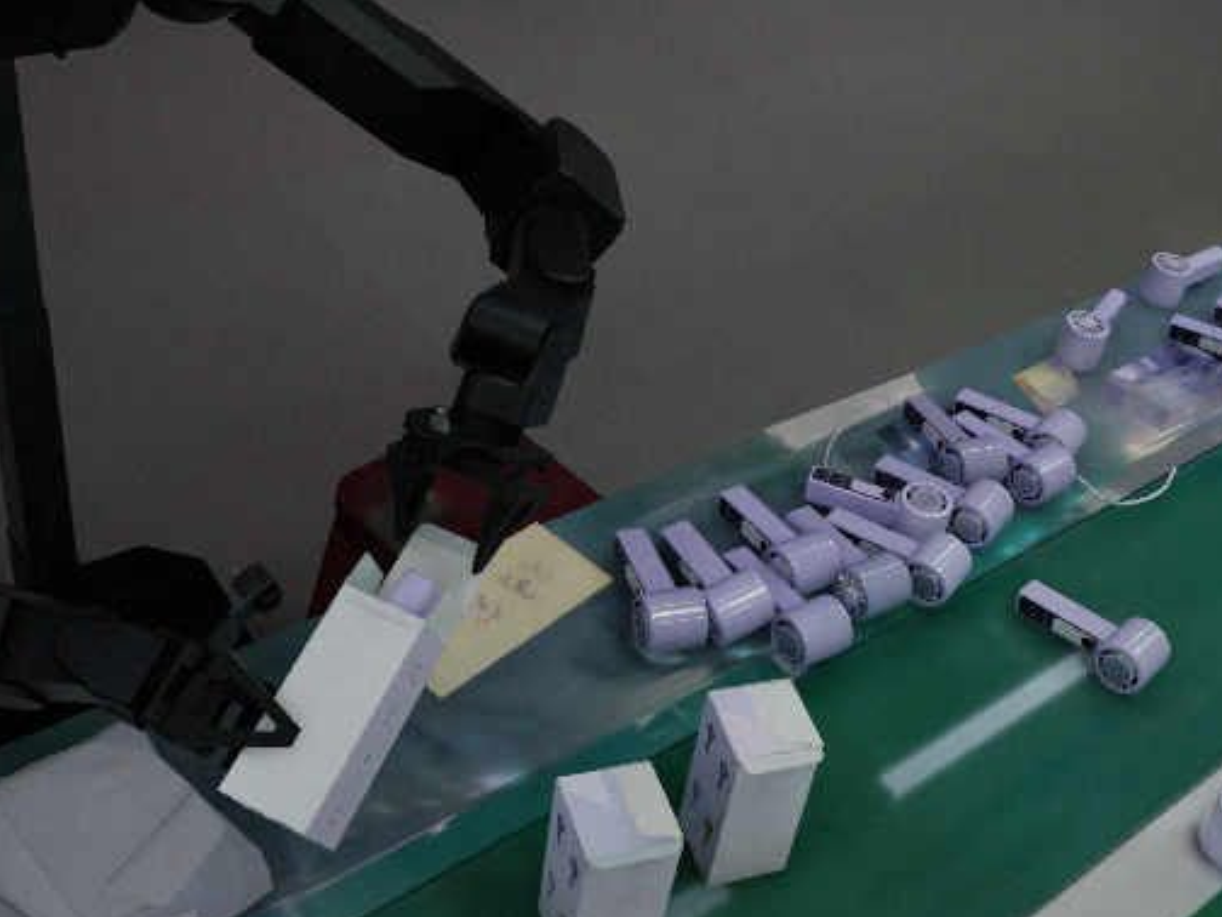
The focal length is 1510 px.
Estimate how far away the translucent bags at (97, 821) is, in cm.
112.0
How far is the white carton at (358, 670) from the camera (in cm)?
115.2
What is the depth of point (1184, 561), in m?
1.678
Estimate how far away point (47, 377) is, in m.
1.445
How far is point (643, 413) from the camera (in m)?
2.901
